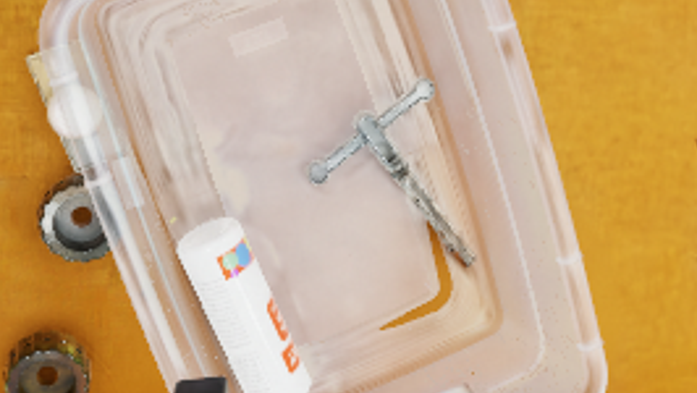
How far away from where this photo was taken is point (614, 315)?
2.949 feet

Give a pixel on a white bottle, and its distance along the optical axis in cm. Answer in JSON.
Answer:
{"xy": [226, 250], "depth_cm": 74.3}

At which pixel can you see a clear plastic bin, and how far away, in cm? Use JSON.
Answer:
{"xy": [271, 69], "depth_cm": 76.6}

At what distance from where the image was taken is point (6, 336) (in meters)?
0.77

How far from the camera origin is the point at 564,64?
833mm

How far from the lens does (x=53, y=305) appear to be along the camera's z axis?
77.5cm

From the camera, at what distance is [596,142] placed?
0.86 m

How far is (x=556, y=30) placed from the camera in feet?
2.71

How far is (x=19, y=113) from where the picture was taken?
73.5 centimetres

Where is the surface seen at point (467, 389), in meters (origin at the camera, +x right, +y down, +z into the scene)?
(0.087, 0.141, 0.800)

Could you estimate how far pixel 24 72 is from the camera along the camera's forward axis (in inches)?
28.72

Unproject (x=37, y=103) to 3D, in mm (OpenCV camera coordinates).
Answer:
(-216, -65, 737)
